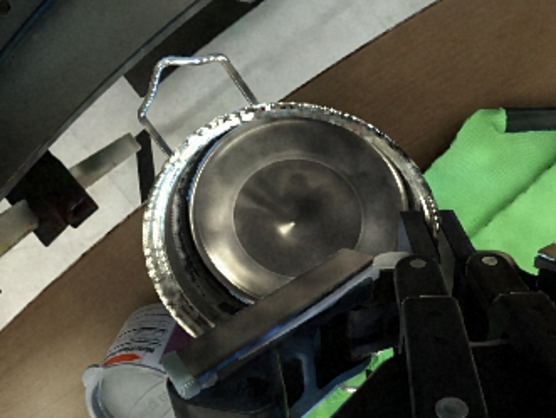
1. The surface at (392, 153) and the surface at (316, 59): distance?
Roughly 78.6 cm.
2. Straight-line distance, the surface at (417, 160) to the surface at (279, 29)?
Roughly 72.4 cm.
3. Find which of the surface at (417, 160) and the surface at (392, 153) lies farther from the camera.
The surface at (417, 160).
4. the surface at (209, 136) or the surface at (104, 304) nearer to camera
The surface at (209, 136).
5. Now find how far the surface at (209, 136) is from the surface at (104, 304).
Roughly 16.0 cm.
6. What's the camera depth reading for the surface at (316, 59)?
Roughly 89.1 cm.
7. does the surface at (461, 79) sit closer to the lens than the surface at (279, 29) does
Yes.
